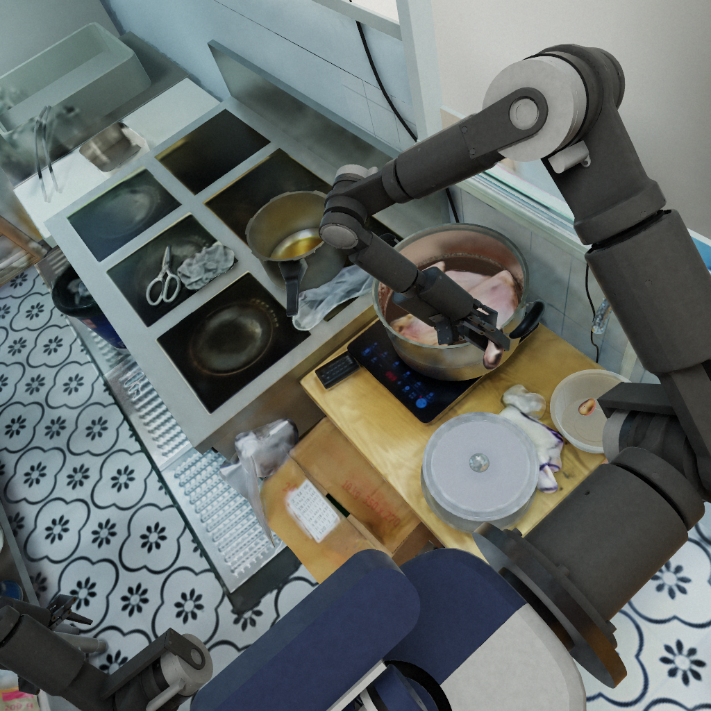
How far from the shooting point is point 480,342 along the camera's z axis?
0.90 m

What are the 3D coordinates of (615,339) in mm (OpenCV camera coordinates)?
(524, -31, 1129)

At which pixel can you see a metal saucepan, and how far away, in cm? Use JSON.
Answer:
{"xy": [287, 231], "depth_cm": 152.0}

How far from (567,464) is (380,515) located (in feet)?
1.40

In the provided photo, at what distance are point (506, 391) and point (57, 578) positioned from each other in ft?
5.94

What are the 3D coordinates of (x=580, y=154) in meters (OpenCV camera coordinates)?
(0.188, -0.168, 0.468)

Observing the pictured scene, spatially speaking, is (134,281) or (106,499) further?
(106,499)

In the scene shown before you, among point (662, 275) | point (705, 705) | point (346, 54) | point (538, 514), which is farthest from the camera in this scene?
point (705, 705)

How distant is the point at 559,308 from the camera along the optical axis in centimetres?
121.9

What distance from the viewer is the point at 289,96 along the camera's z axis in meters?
1.57

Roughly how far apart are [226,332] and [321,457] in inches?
15.64

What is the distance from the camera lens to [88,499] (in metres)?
2.20

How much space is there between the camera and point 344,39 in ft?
3.98

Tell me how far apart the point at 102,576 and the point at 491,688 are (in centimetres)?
196.4

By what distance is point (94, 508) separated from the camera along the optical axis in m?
2.17

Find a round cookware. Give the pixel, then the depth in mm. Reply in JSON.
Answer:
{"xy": [468, 462], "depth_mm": 1106}

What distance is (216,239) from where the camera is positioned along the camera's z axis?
1.61m

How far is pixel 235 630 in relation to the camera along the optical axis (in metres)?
1.81
